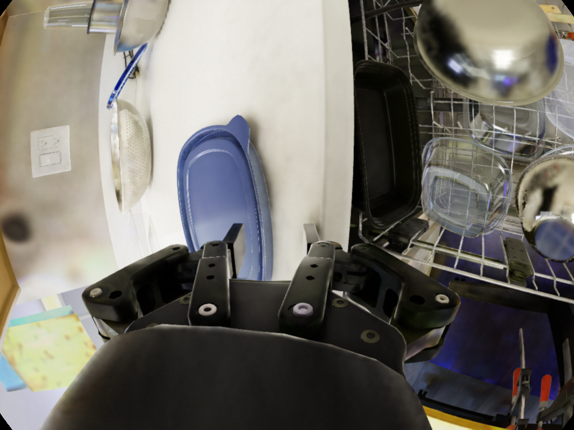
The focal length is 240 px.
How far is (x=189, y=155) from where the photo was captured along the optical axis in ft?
0.867

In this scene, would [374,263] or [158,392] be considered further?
[374,263]

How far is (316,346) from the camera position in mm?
27

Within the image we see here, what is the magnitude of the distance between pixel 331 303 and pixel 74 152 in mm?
724

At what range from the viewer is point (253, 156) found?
0.182m

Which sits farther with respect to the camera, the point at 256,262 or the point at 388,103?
the point at 388,103

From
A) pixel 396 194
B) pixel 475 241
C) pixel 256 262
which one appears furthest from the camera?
pixel 475 241

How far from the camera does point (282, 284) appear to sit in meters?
0.083

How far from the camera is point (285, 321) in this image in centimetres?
5.6

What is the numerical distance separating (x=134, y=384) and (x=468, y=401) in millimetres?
1624

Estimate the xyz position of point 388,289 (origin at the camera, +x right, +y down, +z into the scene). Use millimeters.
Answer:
(41, 30, 89)

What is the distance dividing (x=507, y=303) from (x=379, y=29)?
969 mm

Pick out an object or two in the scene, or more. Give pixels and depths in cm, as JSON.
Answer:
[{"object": "clear container", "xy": [459, 200], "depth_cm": 30.7}, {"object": "steel bowl", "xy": [132, 26], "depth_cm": 26.7}, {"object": "blue lid", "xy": [135, 57], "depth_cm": 35.4}, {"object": "metal colander", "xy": [125, 160], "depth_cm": 35.4}]

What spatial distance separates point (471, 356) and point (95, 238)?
5.243ft

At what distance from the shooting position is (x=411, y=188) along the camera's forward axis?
1.213ft

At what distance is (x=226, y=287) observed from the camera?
72mm

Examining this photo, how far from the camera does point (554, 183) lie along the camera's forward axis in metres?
0.178

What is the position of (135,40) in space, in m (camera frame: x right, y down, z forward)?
(-0.286, -0.329, 0.305)
